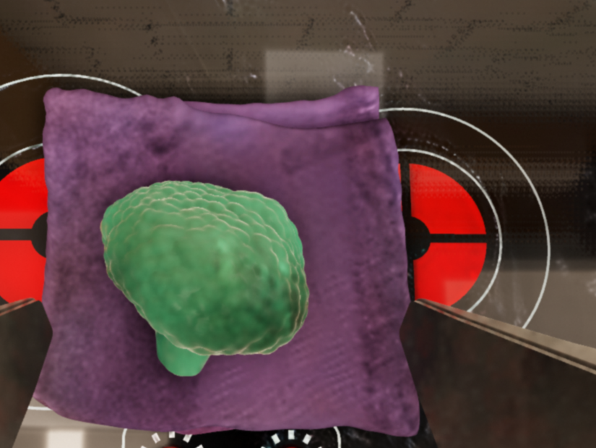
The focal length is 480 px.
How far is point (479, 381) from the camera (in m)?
0.071
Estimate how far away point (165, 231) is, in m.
0.098
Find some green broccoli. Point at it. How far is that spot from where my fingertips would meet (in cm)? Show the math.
Where the fingertips would meet: pixel (225, 314), depth ≈ 10.0 cm
Green broccoli: pixel (233, 260), depth ≈ 9.3 cm
Forward = object depth − fingertip depth = 9.3 − 10.0 = -0.7 cm
Right of the fingertips ≈ 0.2 cm
Down from the fingertips ≈ -1.2 cm
Total distance = √(forward² + right² + down²) = √((-0.7)² + 0.2² + (-1.2)²) = 1.4 cm
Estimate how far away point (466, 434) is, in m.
0.076
